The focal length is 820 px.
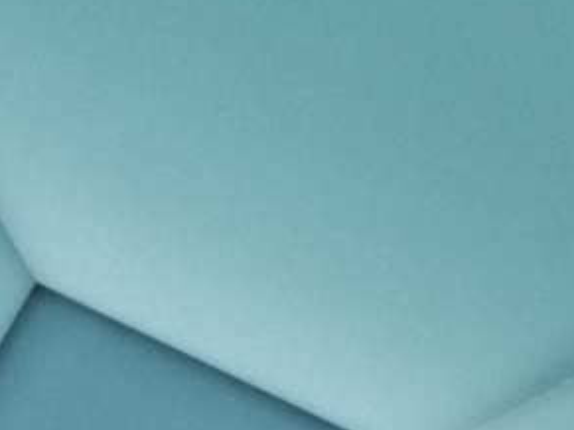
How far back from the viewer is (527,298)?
17.3cm

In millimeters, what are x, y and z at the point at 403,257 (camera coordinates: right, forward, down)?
(24, 179, 9)

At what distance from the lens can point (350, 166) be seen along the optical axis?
0.506 ft

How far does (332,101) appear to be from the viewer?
13.7 cm

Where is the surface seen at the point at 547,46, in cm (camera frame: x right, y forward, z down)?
(3.2, 10.8, -2.1)

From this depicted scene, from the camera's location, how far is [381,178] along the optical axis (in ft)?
0.50

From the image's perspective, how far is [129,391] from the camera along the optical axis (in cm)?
34.2

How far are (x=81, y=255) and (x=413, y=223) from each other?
0.16m

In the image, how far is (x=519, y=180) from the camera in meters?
0.14

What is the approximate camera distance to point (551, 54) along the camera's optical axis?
4.30 inches

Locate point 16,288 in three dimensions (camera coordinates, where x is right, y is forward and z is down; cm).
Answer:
(-11.6, 33.8, 3.2)

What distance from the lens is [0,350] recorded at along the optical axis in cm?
34.4

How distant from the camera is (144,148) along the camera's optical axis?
18.4cm
